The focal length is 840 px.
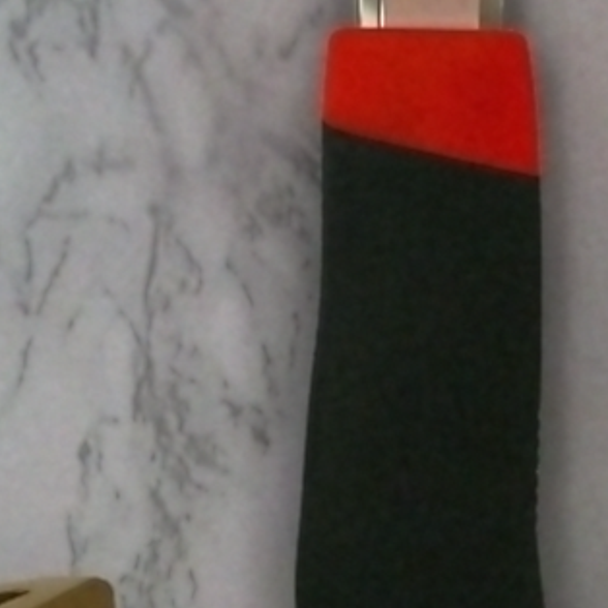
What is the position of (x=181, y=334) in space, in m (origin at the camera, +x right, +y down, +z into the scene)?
(-0.018, 0.004, 0.135)

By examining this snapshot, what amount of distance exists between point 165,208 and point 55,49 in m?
0.027

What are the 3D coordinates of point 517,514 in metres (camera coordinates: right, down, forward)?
(0.031, 0.030, 0.120)

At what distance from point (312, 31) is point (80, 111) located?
36 millimetres

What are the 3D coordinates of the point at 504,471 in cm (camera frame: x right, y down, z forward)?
(2.9, 2.4, 11.8)

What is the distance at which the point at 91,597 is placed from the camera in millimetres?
81

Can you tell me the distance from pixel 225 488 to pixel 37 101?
6.6 centimetres

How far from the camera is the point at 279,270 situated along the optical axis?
131 millimetres

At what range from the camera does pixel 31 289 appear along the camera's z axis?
5.31 inches

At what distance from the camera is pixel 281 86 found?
0.124 m

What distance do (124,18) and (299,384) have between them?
6.1cm

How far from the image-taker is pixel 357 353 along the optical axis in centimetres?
11.5

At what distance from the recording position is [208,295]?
13.3 cm

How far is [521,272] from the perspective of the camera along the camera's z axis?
4.35 inches

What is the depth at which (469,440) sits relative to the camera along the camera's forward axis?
0.382ft

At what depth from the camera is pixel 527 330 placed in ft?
0.370
